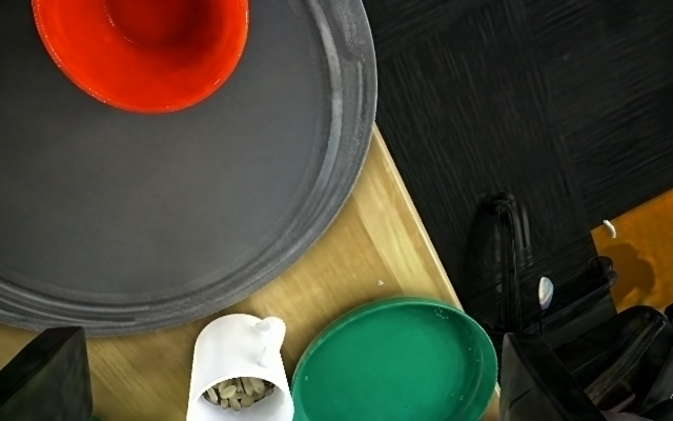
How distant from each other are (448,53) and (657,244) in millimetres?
796

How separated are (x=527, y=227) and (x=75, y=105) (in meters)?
1.219

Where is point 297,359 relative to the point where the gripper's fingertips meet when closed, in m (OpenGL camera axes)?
(-0.025, -0.096, -0.360)

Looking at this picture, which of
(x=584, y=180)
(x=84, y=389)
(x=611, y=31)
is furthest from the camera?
(x=584, y=180)

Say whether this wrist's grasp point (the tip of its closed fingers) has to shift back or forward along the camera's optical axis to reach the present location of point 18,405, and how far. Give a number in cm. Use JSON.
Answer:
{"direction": "back", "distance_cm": 4.3}

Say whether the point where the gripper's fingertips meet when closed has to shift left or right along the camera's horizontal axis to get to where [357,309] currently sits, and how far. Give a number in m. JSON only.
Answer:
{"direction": "right", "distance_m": 0.025}

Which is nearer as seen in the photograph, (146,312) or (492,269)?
(146,312)

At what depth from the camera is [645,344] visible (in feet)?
3.121

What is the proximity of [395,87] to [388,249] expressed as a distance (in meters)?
0.793

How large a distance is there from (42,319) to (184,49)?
22.3 centimetres

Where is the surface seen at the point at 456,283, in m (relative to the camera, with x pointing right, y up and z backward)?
(0.296, -0.180, -1.441)

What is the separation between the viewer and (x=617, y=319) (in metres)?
1.009

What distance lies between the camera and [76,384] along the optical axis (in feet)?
0.389

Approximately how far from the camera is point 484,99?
4.122 ft

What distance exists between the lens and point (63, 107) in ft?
1.235

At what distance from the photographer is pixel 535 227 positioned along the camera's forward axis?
142.0cm

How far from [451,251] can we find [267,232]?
101.6cm

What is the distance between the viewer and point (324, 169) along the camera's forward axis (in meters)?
0.426

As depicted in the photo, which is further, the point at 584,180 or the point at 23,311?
the point at 584,180

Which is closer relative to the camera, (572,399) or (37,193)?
(572,399)

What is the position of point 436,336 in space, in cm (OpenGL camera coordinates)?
(8.8, -11.0, -51.3)

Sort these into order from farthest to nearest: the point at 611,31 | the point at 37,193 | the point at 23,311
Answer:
the point at 611,31 → the point at 23,311 → the point at 37,193

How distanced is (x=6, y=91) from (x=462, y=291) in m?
1.236

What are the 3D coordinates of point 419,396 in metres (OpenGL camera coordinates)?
(0.076, -0.170, -0.538)

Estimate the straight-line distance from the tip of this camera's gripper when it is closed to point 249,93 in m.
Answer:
0.286

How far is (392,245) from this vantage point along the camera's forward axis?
47.0 centimetres

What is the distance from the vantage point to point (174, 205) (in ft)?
1.370
